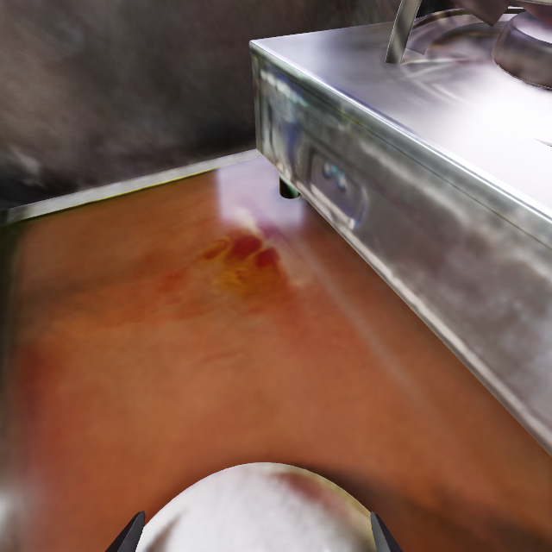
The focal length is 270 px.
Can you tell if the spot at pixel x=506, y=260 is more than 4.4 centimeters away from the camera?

yes

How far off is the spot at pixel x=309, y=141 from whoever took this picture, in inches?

7.1

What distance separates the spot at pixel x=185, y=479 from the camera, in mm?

131

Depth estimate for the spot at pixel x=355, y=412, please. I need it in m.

0.147

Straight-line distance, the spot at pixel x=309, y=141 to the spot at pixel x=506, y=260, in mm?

133

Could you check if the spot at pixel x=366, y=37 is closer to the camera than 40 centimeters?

yes

